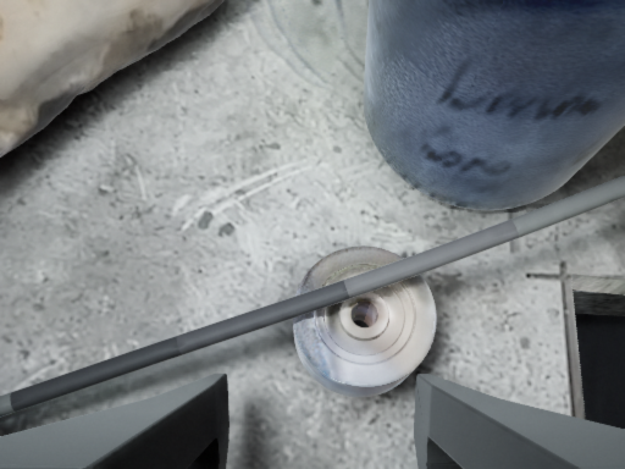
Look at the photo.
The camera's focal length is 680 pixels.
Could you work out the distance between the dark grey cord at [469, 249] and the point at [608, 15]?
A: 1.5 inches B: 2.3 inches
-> B
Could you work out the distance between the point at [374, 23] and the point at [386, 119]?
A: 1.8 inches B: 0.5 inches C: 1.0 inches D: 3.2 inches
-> C
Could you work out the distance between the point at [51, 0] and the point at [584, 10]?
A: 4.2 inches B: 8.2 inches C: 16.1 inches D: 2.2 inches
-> A
